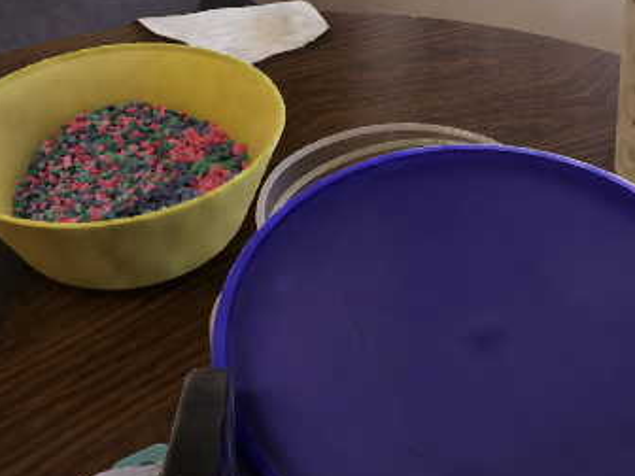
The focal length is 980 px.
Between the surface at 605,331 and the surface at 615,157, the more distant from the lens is the surface at 615,157.
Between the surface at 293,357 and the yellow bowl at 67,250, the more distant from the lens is the yellow bowl at 67,250.
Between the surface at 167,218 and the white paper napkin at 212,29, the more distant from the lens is the white paper napkin at 212,29.
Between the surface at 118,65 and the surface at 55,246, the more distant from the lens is the surface at 118,65.
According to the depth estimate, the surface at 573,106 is 61.6 centimeters from the camera.
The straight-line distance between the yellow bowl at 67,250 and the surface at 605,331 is 32.9 centimeters.
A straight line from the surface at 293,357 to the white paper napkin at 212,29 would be 57.0 centimeters long.
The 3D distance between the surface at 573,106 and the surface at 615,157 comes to 6.9 centimeters.
